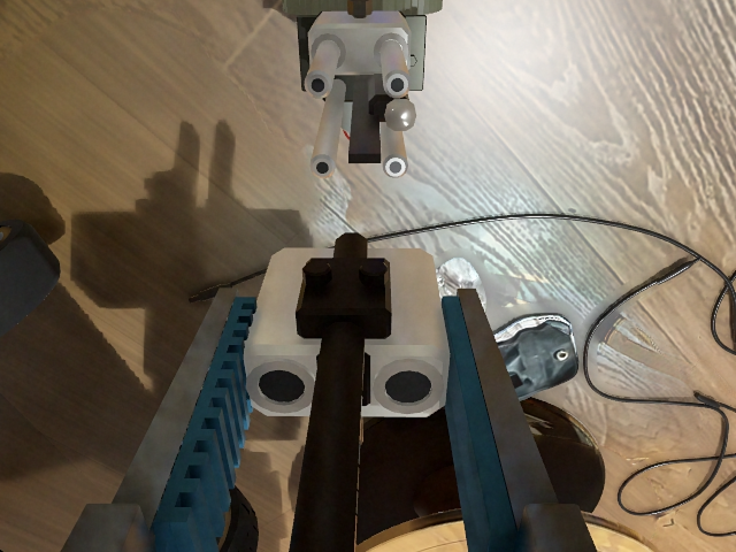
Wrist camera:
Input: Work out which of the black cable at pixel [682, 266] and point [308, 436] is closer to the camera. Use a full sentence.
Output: Between the black cable at pixel [682, 266] and point [308, 436], the one that comes first in depth is point [308, 436].
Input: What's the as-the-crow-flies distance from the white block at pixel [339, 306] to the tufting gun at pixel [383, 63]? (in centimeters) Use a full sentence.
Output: Taking depth into account, the white block at pixel [339, 306] and the tufting gun at pixel [383, 63] are 10.3 centimeters apart.
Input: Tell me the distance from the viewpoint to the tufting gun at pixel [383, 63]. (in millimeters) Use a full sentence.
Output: The camera sees the tufting gun at pixel [383, 63] at a depth of 163 millimeters.
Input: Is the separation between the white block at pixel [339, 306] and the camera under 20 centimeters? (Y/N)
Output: Y
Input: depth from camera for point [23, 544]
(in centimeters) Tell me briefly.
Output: Along the camera's viewing axis, point [23, 544] is 73.0 centimeters out.
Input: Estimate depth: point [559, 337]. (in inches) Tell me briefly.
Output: Point [559, 337] has a depth from the camera of 20.6 inches.
